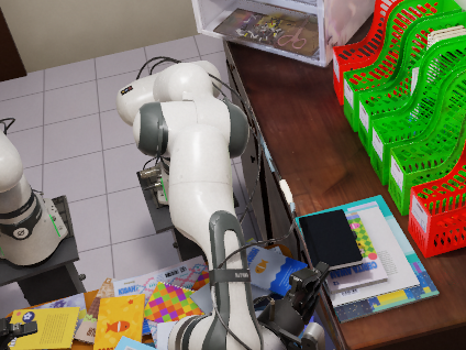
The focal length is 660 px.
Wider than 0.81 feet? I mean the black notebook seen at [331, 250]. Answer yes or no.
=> no
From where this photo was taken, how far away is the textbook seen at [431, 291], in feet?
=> 4.1
